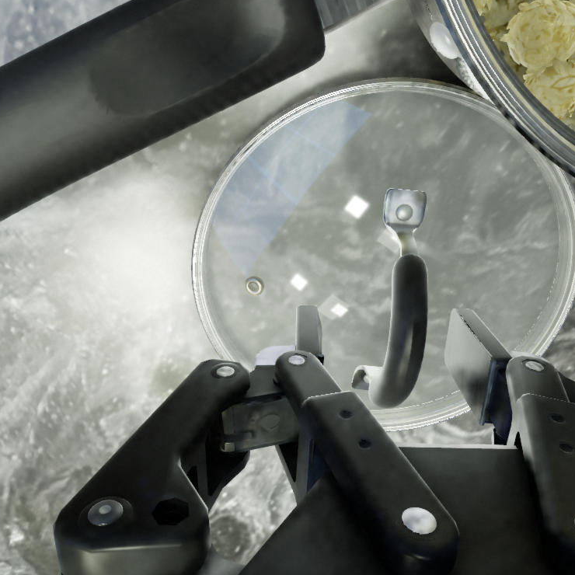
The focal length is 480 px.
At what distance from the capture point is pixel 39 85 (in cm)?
8.0

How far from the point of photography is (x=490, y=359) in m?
0.133

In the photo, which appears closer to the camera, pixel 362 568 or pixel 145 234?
pixel 362 568

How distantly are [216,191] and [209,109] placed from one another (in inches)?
4.10

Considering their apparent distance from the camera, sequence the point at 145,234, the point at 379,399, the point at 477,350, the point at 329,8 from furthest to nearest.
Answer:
the point at 145,234 > the point at 379,399 > the point at 477,350 > the point at 329,8

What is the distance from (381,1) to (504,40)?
0.283 ft

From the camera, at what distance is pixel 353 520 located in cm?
8.0

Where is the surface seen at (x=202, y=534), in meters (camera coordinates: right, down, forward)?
(-0.013, 0.039, 0.076)

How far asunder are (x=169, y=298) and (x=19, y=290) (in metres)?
0.074

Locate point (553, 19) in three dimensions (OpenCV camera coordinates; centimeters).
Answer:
(8.2, -8.2, 14.7)

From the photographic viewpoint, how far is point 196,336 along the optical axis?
24.2 cm

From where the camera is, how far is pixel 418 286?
154 millimetres

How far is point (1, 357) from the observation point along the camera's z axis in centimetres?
25.3

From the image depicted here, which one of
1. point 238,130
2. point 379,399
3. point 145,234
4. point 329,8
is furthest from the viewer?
point 145,234

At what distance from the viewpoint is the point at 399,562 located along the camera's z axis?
0.069 meters

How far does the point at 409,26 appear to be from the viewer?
17.6 centimetres

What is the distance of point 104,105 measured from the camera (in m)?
0.083

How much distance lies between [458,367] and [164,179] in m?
0.140

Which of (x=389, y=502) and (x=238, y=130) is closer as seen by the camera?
(x=389, y=502)

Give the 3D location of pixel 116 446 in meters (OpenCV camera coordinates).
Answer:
(-0.099, 0.092, 0.278)
